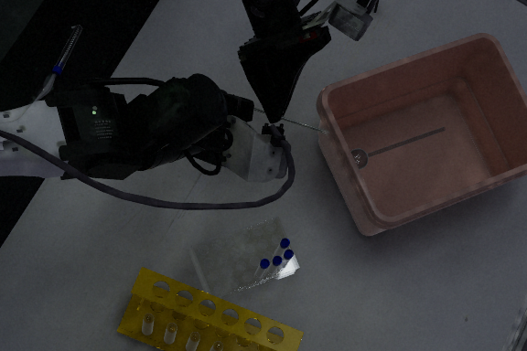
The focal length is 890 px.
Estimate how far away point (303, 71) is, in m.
1.353
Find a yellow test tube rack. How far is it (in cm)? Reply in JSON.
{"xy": [184, 316], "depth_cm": 123.2}
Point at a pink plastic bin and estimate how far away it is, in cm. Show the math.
Location: (475, 122)
Endpoints: (330, 168), (524, 91)
Apparent span = sqrt((524 - 330)^2 + (168 - 91)^2) = 209 px
Real span ≈ 29.5 cm
Depth = focal length * real span / apparent span = 890 * 29.5 / 209 = 125.6 cm
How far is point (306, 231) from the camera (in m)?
1.298
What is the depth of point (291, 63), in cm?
104.2
